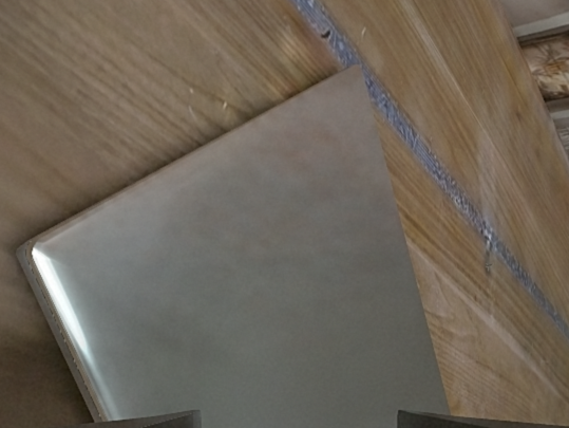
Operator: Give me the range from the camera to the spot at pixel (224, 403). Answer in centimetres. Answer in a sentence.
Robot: I'd say 24 centimetres.
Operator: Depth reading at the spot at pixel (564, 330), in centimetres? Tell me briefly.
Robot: Close to 81 centimetres.
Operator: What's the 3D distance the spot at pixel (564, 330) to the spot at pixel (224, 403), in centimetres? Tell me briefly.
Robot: Around 70 centimetres, point to point.
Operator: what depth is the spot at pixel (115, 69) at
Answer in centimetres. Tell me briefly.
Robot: 23 centimetres, roughly.
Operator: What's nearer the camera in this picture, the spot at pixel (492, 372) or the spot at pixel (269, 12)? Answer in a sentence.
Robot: That would be the spot at pixel (269, 12).
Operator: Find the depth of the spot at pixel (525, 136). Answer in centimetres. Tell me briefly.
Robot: Roughly 71 centimetres from the viewpoint.
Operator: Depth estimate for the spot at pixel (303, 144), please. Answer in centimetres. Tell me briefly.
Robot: Estimated at 30 centimetres.
